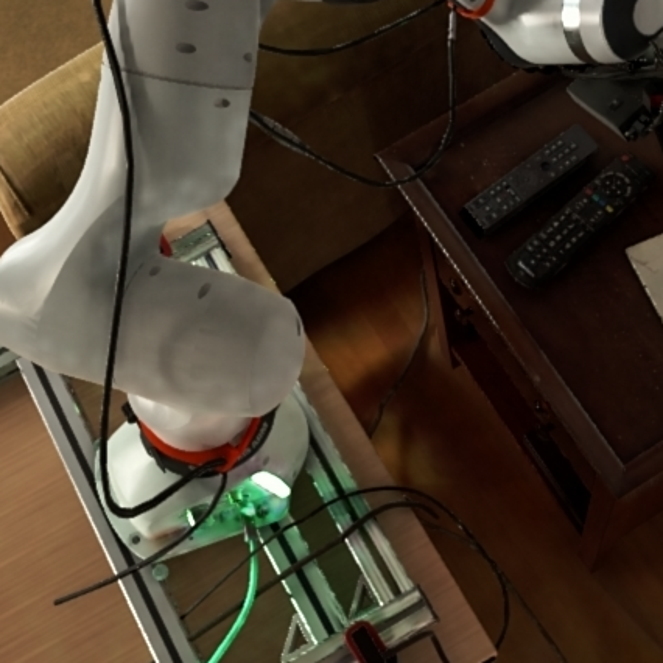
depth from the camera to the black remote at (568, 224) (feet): 4.4
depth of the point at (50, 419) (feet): 4.2
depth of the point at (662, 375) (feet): 4.2
